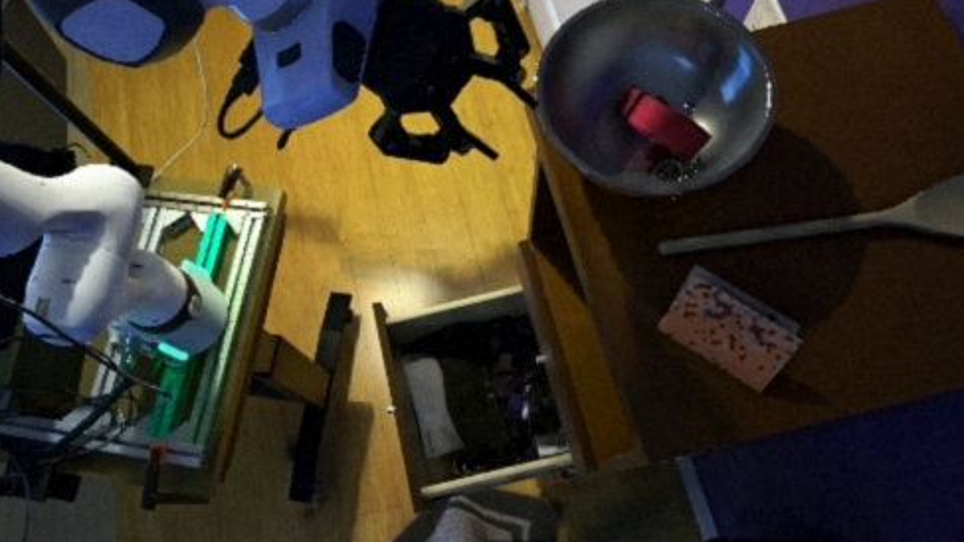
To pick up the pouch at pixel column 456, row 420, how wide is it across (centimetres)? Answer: 15.0 centimetres
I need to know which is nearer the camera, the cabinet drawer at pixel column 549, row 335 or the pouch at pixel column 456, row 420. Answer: The cabinet drawer
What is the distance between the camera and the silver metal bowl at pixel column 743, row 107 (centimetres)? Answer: 58.4 centimetres
